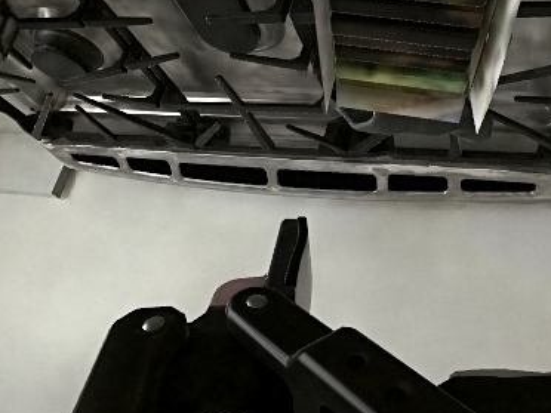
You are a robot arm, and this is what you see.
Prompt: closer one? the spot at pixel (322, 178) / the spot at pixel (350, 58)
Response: The spot at pixel (350, 58) is closer.

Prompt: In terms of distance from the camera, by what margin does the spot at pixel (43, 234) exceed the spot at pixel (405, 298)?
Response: by 8.8 inches

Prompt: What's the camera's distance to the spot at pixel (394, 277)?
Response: Its depth is about 28.1 inches.

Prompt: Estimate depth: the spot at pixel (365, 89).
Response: Around 14.2 inches.

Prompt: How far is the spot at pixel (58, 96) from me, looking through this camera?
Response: Looks like 34.4 inches.

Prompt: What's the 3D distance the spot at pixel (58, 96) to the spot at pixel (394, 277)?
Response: ~22.2 inches

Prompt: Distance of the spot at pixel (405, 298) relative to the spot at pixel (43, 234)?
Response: My estimate is 22.3 inches.

